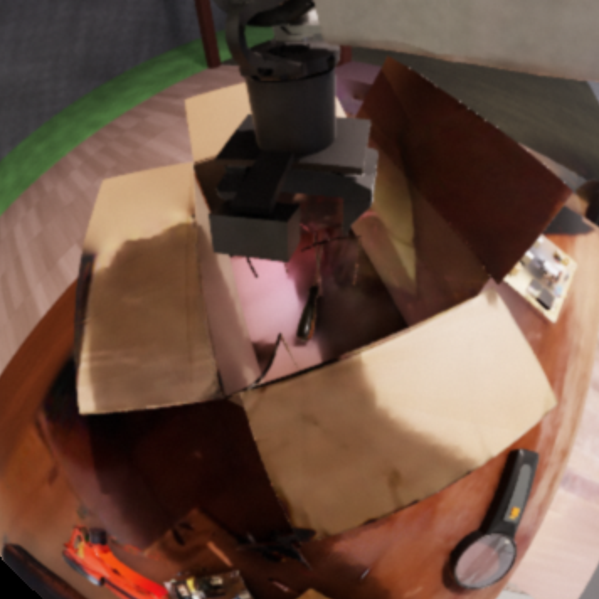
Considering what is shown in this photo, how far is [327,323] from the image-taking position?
1.326ft

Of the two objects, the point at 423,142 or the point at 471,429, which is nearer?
the point at 471,429

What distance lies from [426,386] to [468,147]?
0.626 feet

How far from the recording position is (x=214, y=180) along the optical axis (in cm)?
34.4

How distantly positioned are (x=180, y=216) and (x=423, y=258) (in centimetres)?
24.6

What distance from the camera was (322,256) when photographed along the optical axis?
45.8 centimetres

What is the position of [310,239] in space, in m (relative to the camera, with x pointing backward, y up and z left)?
(-0.477, 0.095, -0.017)

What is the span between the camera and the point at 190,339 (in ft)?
0.661

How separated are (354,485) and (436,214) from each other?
22.7 centimetres

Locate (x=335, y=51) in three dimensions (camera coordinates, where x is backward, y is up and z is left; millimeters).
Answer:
(-127, 137, -17)

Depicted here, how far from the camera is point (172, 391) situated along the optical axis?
0.591ft

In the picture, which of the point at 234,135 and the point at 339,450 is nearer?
the point at 339,450

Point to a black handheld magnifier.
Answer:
(485,551)

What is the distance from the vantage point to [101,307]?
0.200m

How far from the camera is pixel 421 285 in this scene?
0.319m

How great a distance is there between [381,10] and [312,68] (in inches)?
2.80

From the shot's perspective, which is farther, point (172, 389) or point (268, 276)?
point (268, 276)

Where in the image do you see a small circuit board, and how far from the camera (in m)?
(236, 594), 0.236 m

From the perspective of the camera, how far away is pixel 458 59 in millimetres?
63
